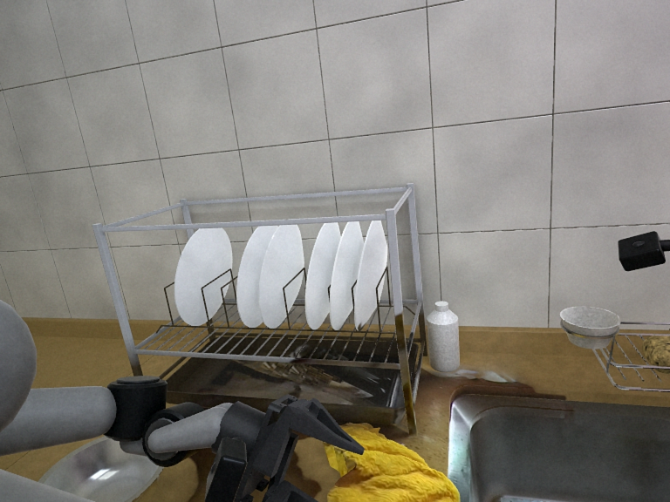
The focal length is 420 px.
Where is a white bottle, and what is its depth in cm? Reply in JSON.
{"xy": [445, 337], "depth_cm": 78.4}
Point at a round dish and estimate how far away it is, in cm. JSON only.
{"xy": [570, 318], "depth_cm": 61.1}
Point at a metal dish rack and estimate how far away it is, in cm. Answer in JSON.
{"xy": [101, 228], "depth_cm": 70.6}
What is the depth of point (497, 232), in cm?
79.7
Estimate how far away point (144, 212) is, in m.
1.004
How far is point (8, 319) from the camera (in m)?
0.194
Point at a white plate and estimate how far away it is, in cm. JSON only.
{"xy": [367, 271], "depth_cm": 64.8}
